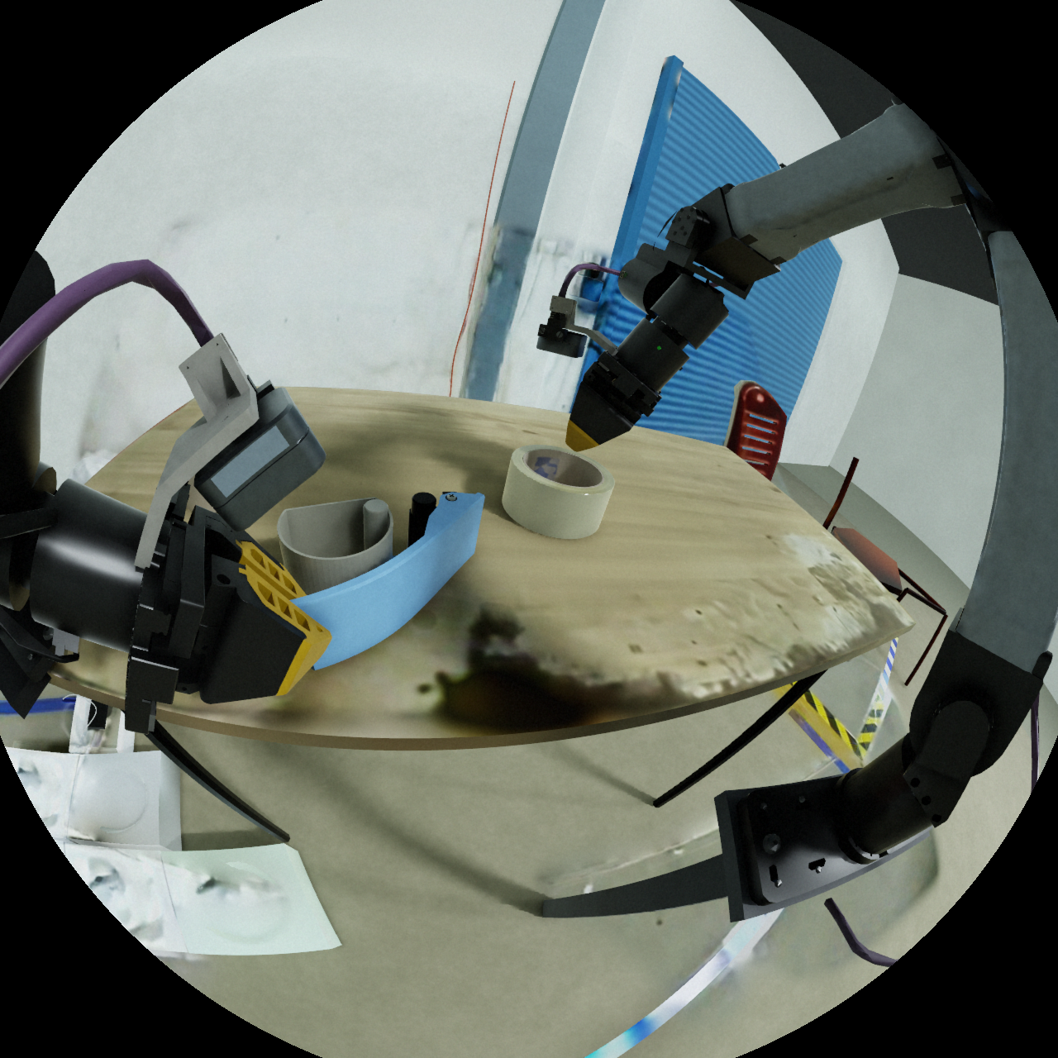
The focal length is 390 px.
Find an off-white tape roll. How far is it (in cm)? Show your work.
Location: (545, 499)
Endpoints: (507, 475), (605, 508)
Span in pixels = √((605 - 507)² + (508 - 475)²) = 103 px
True span ≈ 9.6 cm
Depth = focal length × true span / span in pixels = 390 × 9.6 / 103 = 36.3 cm
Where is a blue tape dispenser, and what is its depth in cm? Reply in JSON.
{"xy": [359, 577], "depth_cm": 18.3}
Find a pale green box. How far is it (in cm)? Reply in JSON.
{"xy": [269, 887], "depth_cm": 39.0}
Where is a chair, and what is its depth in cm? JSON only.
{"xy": [880, 564], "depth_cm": 131.3}
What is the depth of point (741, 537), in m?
0.450
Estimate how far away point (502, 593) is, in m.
0.279
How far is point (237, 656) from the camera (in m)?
0.117
